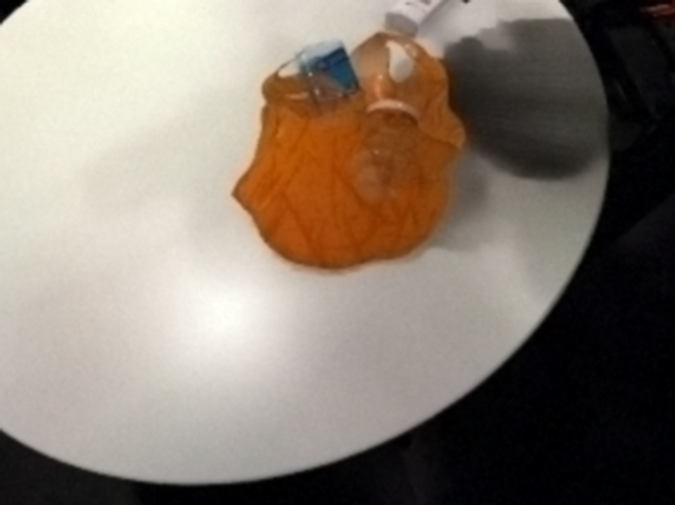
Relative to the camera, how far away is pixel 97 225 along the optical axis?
0.48 m

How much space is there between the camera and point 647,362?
1.52 metres

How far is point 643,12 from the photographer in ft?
2.25

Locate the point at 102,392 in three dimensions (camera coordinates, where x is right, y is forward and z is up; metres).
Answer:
(-0.223, 0.422, -0.127)

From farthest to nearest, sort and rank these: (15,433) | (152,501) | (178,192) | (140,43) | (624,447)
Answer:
(624,447) > (152,501) > (140,43) > (178,192) > (15,433)

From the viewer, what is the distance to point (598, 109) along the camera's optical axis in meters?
0.54

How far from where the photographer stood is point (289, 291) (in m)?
0.46

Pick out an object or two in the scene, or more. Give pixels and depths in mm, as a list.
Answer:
- orange plastic bag (352, 164): 413 mm

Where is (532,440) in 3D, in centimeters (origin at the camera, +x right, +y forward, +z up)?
(41.4, 144.5, -41.6)

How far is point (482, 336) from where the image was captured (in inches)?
17.73

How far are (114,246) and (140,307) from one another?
7.9cm

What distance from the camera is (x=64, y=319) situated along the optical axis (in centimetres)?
44.5

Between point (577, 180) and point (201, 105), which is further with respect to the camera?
point (201, 105)

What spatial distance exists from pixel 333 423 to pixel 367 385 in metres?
0.04

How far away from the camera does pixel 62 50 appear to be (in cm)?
59.8

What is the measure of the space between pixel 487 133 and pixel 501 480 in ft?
3.63

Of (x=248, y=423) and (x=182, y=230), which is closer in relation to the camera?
(x=248, y=423)

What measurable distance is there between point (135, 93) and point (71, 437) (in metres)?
0.41
